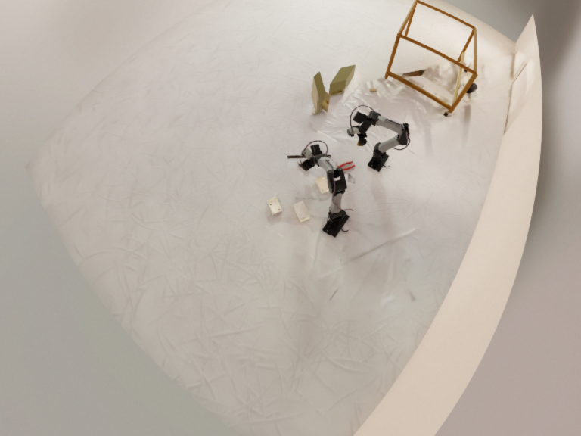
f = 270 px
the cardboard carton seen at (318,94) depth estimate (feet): 6.4
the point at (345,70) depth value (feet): 7.1
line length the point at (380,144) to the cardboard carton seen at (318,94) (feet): 2.0
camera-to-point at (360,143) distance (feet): 5.8
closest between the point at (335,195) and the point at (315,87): point at (335,195)
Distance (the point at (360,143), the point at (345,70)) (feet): 2.9
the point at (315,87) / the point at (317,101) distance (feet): 0.4
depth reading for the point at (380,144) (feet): 6.0
